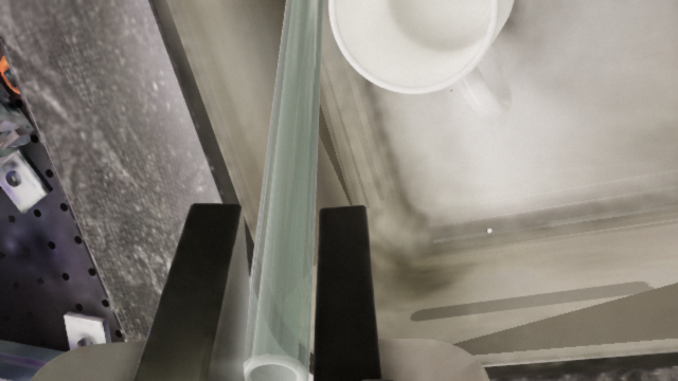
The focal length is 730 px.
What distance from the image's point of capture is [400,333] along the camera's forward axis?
371 mm

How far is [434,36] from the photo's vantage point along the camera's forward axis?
40.7cm

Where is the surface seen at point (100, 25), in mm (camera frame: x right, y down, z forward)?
(-103, -71, 316)

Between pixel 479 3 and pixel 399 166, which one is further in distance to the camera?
pixel 399 166

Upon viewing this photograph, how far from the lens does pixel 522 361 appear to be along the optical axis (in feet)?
1.046

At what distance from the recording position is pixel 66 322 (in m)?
0.535

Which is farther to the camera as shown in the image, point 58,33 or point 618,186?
point 618,186

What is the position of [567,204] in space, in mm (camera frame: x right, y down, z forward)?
(131, 8, 420)

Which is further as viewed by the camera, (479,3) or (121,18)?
(479,3)

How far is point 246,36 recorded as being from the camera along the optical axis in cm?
36.3

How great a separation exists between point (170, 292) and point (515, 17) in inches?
13.82

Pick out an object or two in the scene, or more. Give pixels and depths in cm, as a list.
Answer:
- straw (300, 73): 15.6 cm

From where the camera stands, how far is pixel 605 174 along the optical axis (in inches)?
16.11

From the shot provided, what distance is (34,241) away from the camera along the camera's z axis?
0.526 m

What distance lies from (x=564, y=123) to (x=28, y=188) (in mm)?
356

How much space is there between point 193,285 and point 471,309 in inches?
11.91

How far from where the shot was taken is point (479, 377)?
0.076 metres

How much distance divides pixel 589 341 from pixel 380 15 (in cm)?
19.6
